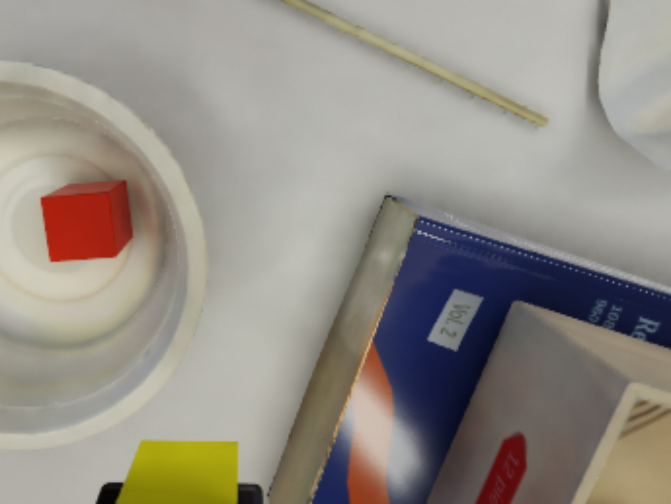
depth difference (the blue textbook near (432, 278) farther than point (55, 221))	37 mm.
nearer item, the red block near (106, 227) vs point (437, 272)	The red block near (106, 227).
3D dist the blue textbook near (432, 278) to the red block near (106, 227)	140 mm.
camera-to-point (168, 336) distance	188 mm.
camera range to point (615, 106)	246 mm.
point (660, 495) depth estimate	273 mm.
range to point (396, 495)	248 mm.
